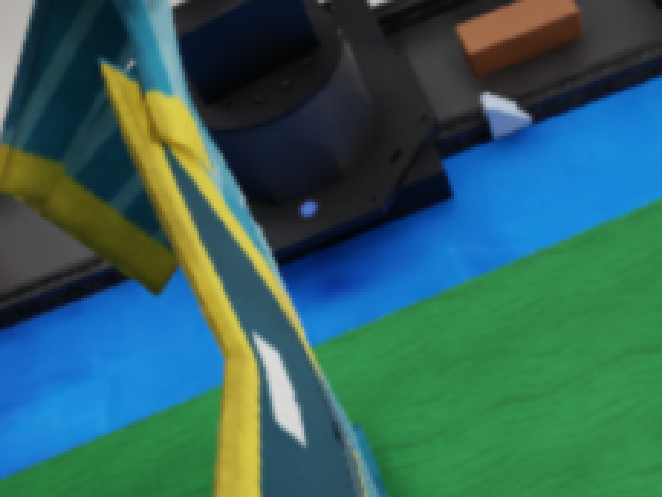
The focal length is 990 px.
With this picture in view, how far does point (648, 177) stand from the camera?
2.199 ft

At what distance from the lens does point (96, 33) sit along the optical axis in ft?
0.99

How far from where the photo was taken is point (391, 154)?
706 mm

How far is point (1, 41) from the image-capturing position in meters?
1.06

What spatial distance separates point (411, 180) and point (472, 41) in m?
0.15

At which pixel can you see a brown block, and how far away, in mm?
[559, 27], 774 mm

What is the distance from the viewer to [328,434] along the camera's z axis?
224 mm

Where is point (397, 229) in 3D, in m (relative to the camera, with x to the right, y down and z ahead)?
(0.048, -0.012, 0.713)

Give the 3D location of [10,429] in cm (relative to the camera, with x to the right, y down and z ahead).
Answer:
(-22.9, 13.0, 70.6)

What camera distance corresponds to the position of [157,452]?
529 millimetres

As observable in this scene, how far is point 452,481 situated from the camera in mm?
461

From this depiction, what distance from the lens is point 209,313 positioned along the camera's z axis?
207 millimetres
